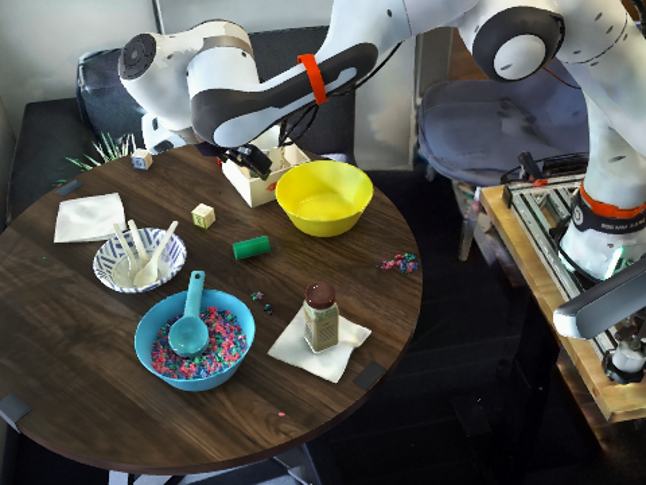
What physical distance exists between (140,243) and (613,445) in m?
1.609

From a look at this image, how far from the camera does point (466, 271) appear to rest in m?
2.736

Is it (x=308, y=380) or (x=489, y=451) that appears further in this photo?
(x=489, y=451)

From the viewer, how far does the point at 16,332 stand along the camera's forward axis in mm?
1162

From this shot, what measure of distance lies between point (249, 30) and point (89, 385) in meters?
1.869

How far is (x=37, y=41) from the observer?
8.336 ft

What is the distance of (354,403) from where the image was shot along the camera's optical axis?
1.055 metres

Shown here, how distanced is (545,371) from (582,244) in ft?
1.083

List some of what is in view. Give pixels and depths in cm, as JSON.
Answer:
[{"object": "white napkin", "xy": [98, 221], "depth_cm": 134.5}, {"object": "yellow bowl", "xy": [314, 201], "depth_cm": 138.7}, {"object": "blue bowl", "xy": [174, 309], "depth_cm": 112.8}, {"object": "green cylinder block", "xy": [253, 248], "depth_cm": 126.5}, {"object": "patterned bowl", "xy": [112, 274], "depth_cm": 124.2}, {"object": "blue scoop", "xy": [181, 336], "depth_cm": 110.7}]

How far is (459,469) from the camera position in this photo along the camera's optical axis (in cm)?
213.2

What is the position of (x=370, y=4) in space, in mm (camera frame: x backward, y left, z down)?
(-931, -61, -302)

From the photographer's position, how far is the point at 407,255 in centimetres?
127.1

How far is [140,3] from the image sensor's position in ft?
8.302

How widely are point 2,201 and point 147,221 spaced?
133.9cm

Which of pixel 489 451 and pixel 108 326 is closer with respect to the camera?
pixel 108 326

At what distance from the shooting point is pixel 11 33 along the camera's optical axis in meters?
2.504

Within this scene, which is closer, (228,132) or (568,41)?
(228,132)

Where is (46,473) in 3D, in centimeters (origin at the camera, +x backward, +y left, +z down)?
(-214.0, 81.4, 67.9)
